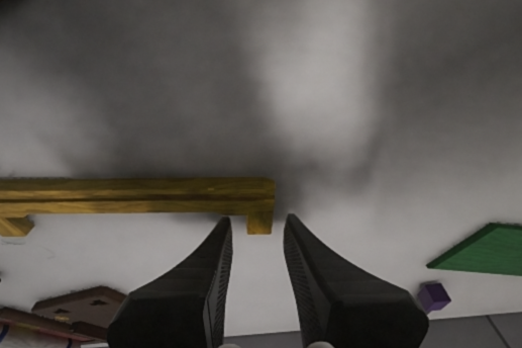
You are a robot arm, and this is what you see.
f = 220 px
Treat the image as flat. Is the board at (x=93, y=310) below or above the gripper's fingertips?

In the image, the board at (x=93, y=310) is below the gripper's fingertips.

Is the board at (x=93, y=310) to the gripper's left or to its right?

left

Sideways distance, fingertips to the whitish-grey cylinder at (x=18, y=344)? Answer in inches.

Roughly 11.3 inches left.

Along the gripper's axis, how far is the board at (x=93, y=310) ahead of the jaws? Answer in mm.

About 49 millimetres.

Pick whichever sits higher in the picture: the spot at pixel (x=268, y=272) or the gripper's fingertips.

In the picture, the gripper's fingertips appear higher than the spot at pixel (x=268, y=272).

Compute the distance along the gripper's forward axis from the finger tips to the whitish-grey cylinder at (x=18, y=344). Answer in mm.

The whitish-grey cylinder at (x=18, y=344): 60 millimetres.

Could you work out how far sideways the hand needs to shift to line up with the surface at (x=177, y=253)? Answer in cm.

About 6.0 centimetres left.

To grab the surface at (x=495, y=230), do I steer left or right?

Right, I think.

